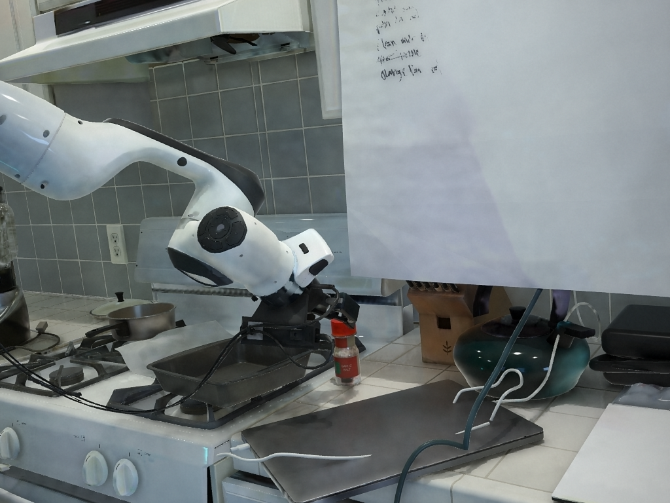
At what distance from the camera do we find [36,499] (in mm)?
1335

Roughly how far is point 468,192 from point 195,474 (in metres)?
0.58

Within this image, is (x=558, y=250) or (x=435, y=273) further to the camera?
(x=435, y=273)

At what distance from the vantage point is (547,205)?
1025 millimetres

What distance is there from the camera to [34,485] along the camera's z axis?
133.2 centimetres

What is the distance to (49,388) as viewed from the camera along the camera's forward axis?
109.0 centimetres

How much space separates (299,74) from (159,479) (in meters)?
0.94

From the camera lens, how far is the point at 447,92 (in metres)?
1.09

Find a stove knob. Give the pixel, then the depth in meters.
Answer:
(128, 471), 1.136 meters

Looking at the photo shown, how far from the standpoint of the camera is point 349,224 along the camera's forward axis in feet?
4.01

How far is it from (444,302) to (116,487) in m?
0.61

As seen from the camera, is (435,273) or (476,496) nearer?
(476,496)

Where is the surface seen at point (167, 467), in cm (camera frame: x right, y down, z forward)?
(-25.5, 33.0, 110.2)

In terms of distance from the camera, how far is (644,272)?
97.4cm

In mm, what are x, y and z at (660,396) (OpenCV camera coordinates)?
(474, 211, 1052)

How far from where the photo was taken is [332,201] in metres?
1.66

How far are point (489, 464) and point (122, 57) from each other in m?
1.40

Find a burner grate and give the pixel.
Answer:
[235,414]

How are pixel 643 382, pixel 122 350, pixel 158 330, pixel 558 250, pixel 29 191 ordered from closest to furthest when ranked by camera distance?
pixel 558 250, pixel 643 382, pixel 122 350, pixel 158 330, pixel 29 191
